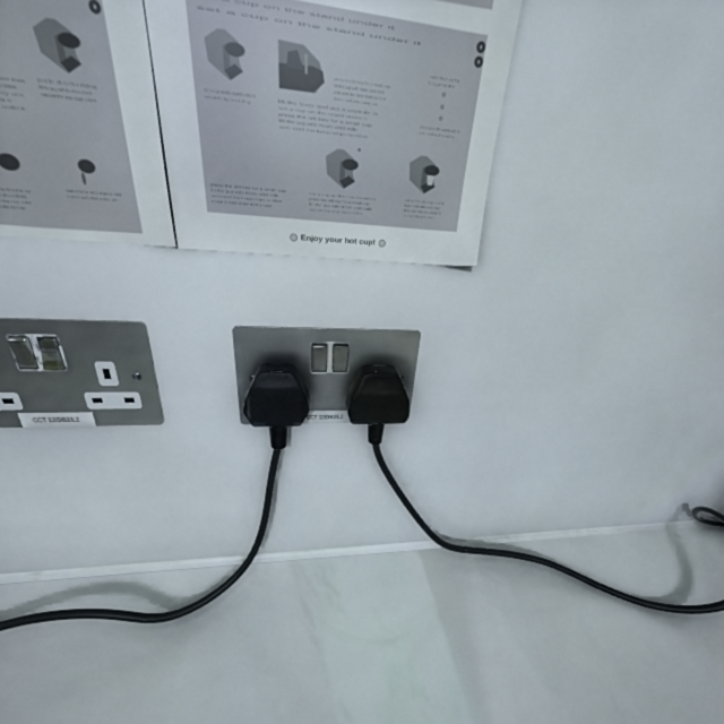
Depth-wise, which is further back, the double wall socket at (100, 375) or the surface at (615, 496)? The surface at (615, 496).
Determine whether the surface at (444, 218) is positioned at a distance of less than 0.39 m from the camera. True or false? True.
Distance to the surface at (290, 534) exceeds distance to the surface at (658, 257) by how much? 0.062 m.
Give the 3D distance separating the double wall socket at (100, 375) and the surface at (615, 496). 0.527 m.
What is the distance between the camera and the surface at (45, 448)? 0.258 m.
